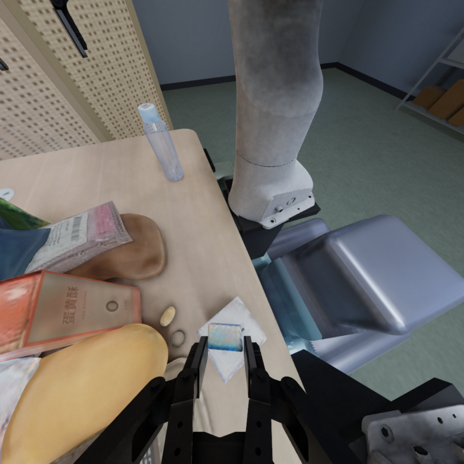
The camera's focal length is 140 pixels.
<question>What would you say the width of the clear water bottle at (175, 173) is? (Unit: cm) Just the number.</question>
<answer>5</answer>
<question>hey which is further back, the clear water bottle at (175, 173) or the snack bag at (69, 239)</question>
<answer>clear water bottle</answer>
